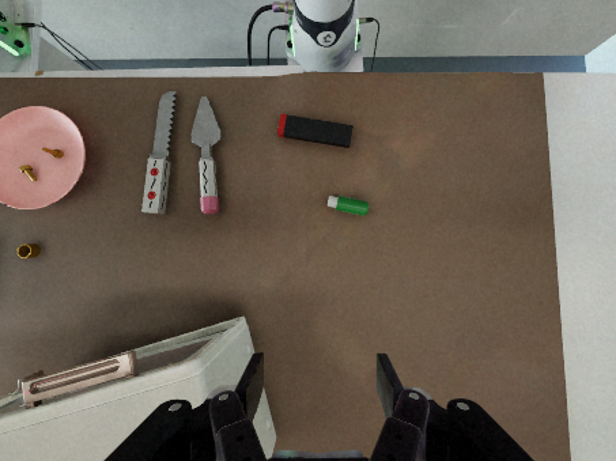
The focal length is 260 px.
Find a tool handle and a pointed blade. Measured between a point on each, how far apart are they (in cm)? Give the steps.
Tool handle: at (206, 173), depth ~ 47.5 cm
Pointed blade: at (203, 123), depth ~ 49.9 cm
Offset across the image ~ 10.3 cm
Depth offset = 49.9 - 47.5 = 2.4 cm
Distance = sqrt(offset across the image**2 + depth offset**2) = sqrt(10.3**2 + 2.4**2) = 10.6 cm
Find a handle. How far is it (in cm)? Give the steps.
Position in the image: (159, 188)
Opposite edges: (153, 213), (159, 159)
Span in pixels = sqrt((159 - 153)**2 + (213 - 159)**2) = 54 px
Real span ~ 10.2 cm
Distance = focal length * real span / span in pixels = 260 * 10.2 / 54 = 49.1 cm
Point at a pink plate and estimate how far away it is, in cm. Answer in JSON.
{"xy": [29, 135], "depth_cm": 50.7}
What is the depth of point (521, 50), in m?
1.268
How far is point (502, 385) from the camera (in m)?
0.465
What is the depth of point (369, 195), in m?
0.487
